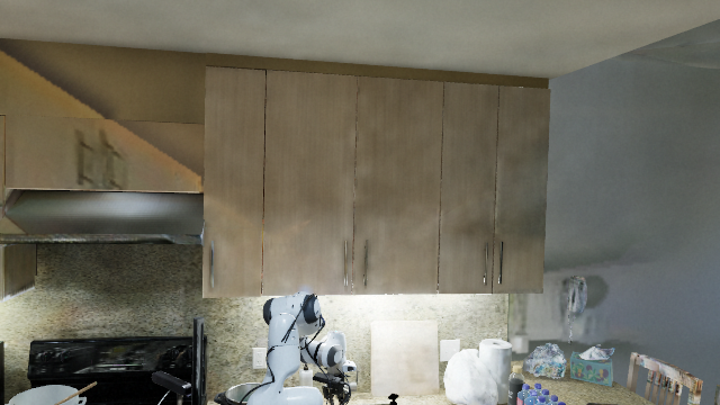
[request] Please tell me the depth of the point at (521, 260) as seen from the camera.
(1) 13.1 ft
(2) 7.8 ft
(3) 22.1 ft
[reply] 2
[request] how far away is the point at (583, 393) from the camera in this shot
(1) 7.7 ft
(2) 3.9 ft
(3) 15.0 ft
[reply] 1
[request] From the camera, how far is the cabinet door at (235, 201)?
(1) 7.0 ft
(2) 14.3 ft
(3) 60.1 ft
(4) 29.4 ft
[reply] 1
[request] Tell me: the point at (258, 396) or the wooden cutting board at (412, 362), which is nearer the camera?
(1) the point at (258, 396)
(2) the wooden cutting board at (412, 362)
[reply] 1
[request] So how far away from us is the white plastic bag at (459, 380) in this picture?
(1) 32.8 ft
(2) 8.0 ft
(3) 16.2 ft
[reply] 2
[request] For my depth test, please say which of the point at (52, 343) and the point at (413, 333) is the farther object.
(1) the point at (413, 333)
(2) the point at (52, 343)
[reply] 1
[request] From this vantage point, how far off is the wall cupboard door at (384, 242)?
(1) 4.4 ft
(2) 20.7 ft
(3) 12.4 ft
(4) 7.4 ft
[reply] 4
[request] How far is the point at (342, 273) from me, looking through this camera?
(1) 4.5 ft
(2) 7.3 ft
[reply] 2
